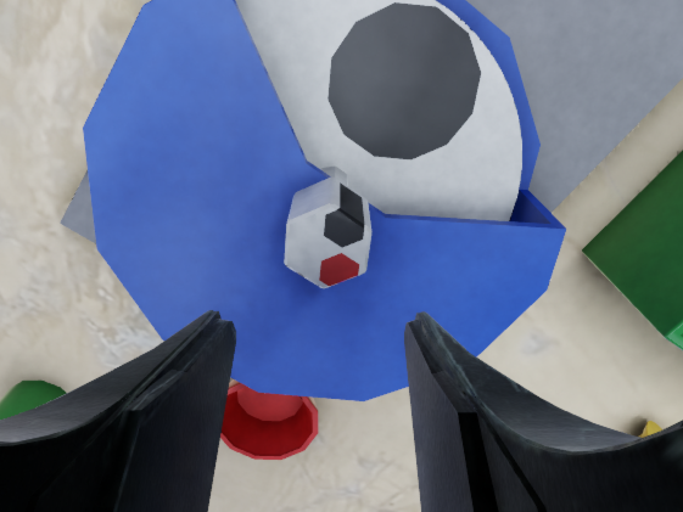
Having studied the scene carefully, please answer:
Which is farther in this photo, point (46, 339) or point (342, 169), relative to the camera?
point (46, 339)

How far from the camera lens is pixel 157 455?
89 mm

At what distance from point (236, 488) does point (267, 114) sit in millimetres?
251

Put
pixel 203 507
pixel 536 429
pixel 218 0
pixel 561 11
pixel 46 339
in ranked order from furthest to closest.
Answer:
pixel 46 339 > pixel 561 11 > pixel 218 0 > pixel 203 507 > pixel 536 429

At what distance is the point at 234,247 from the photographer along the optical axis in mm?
187

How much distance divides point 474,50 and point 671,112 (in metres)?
0.095

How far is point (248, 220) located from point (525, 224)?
0.327 ft

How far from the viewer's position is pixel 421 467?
0.392 feet

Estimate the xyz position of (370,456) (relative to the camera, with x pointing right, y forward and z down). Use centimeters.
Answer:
(1.7, 30.8, 12.0)

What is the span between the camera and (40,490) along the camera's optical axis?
6.0 centimetres

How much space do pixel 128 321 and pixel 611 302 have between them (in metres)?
0.247

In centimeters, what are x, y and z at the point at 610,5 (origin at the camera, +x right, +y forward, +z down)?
(9.9, 18.9, -9.3)

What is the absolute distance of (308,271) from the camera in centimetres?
16.0

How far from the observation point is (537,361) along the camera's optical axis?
0.276 meters

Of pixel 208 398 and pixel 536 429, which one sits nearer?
pixel 536 429

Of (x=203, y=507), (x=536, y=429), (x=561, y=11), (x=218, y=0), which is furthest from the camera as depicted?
(x=561, y=11)

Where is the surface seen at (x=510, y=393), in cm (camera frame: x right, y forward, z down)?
(2.8, 8.6, 2.3)

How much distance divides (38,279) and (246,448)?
13.9cm

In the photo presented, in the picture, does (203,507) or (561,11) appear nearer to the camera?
(203,507)

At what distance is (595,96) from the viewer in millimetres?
204

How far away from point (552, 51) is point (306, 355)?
6.04 inches

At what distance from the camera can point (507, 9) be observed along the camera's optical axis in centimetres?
18.9

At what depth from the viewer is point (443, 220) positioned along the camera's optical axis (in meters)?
0.183
